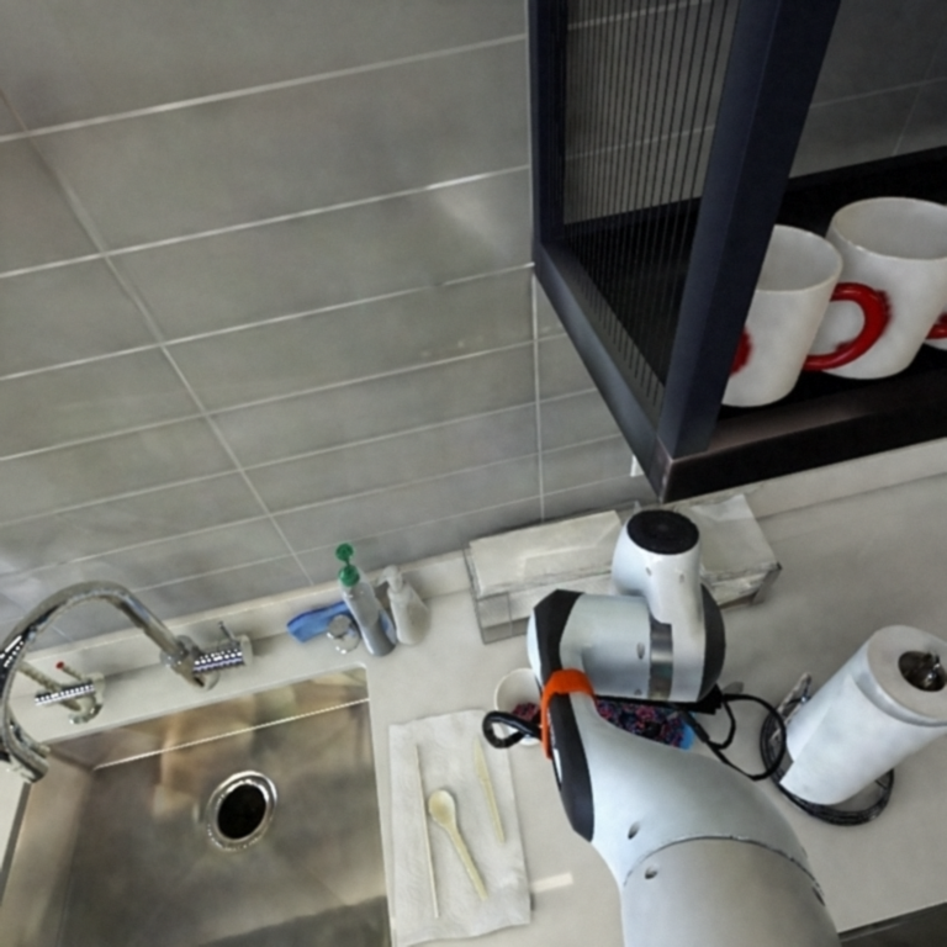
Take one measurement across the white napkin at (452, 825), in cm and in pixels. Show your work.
True span ~ 17.9 cm
Edges: (392, 835), (516, 816)
Apparent span = sqrt((516 - 392)**2 + (835 - 816)**2) = 125 px
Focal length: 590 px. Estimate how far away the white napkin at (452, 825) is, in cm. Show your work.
Distance = focal length * true span / apparent span = 590 * 17.9 / 125 = 84.5 cm
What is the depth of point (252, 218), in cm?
54.8
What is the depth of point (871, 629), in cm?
96.2
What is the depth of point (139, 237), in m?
0.54
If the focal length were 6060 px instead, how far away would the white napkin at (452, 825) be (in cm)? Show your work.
Distance = focal length * true span / apparent span = 6060 * 17.9 / 125 = 867.8 cm
